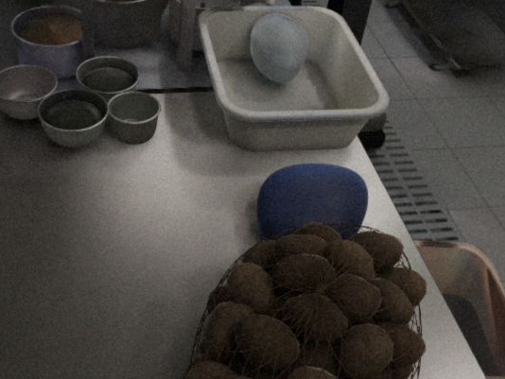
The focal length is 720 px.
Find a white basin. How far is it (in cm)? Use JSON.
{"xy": [287, 96], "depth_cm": 132.6}
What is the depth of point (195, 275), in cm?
98.8
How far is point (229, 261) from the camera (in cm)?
101.2
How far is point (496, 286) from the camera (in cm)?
130.3
